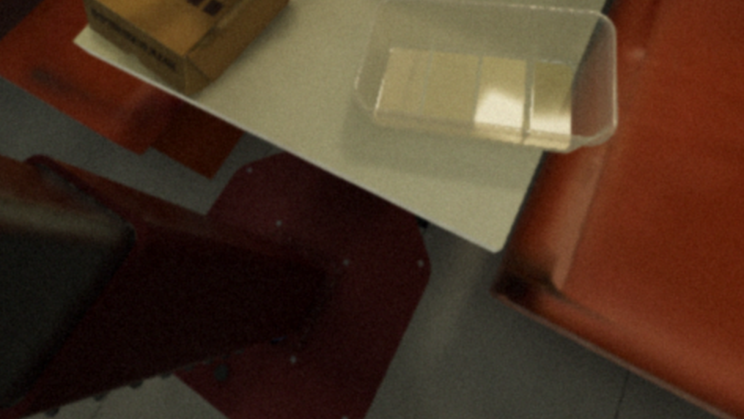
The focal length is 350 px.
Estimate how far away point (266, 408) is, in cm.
66.4
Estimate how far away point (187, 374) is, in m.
0.701
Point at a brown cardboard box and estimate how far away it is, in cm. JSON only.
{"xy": [187, 7], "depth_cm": 40.1}
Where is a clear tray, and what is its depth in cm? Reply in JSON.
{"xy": [439, 52], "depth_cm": 40.0}
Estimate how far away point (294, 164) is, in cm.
83.9
